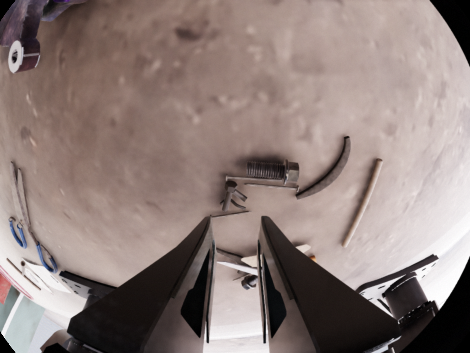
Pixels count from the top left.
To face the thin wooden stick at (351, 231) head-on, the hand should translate 93 mm to the right and 31 mm down.
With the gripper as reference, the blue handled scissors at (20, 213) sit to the left.
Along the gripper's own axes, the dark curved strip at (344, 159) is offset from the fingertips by 65 mm to the right, 31 mm up and 21 mm forward.
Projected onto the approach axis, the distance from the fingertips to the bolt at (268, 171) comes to 14 mm.
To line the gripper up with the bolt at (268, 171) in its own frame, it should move 17 mm to the right and 25 mm up.
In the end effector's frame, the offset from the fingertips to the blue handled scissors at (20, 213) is 274 mm to the left, 35 mm down and 18 mm forward.
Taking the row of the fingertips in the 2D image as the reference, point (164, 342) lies below it.
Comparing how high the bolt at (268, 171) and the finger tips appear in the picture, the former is higher.
